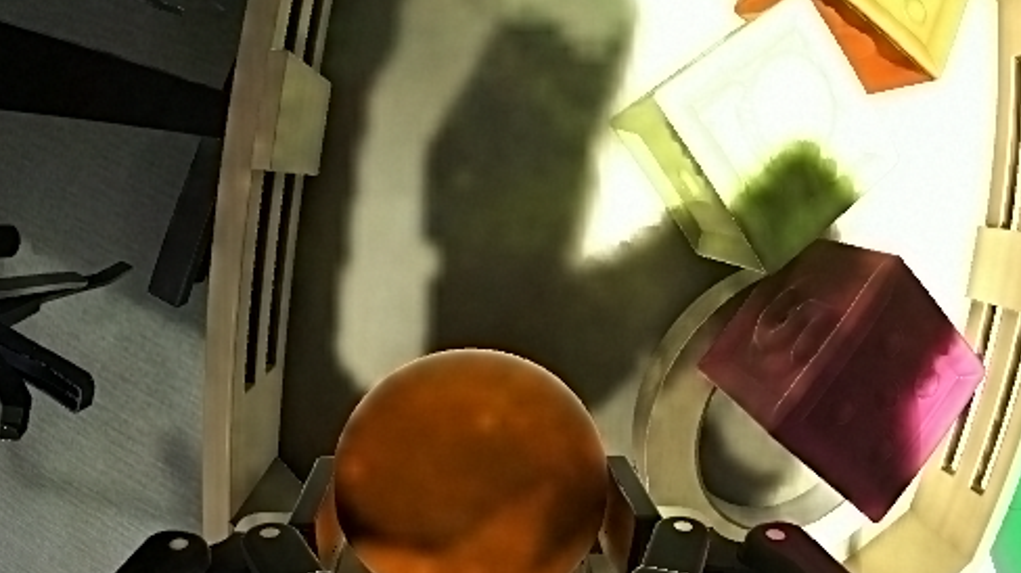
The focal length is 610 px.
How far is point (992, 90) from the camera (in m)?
0.172
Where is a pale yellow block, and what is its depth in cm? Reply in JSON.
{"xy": [716, 122], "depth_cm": 13.3}
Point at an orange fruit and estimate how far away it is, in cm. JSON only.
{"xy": [490, 456], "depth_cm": 12.2}
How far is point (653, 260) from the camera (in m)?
0.189
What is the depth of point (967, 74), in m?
0.171
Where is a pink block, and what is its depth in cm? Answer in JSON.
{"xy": [833, 377], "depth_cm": 12.4}
